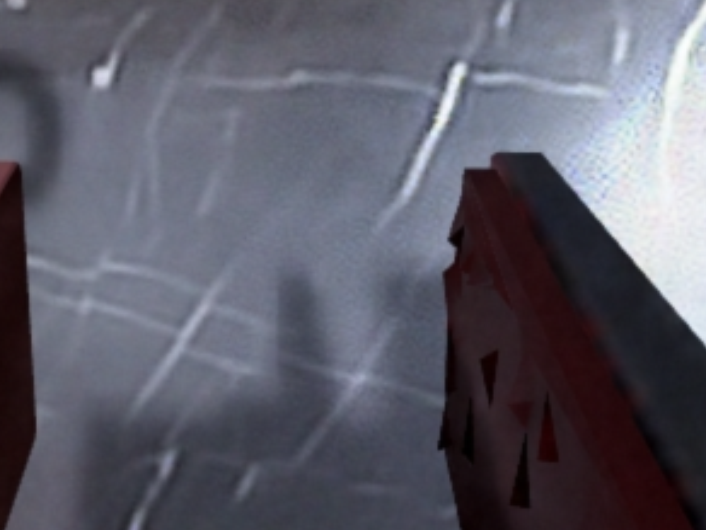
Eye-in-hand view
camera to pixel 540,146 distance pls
273 millimeters
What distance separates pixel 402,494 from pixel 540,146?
86 millimeters
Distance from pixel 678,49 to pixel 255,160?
101 millimeters
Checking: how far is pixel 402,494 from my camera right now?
280 millimeters
